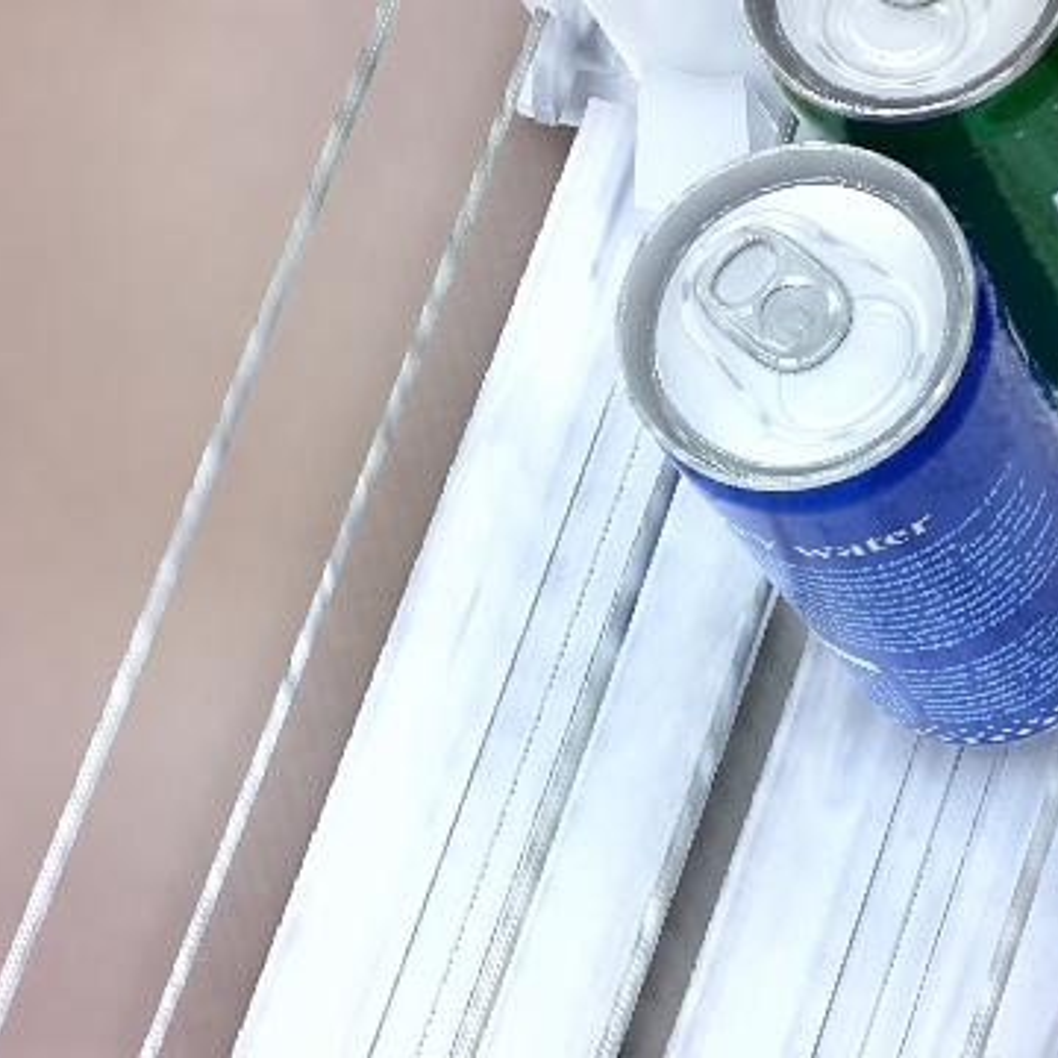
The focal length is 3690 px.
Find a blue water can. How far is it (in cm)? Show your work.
Position in the image: (944, 506)
Edge pixels: (741, 544), (1028, 352)
Size in pixels = √((1028 - 741)² + (544 - 352)²) = 345 px
Physical size ≈ 5.0 cm
Distance from the camera = focal length × physical size / size in pixels = 3690 × 5.0 / 345 = 53.5 cm
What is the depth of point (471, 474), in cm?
66.7
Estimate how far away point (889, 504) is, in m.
0.513
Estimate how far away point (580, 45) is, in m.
0.683
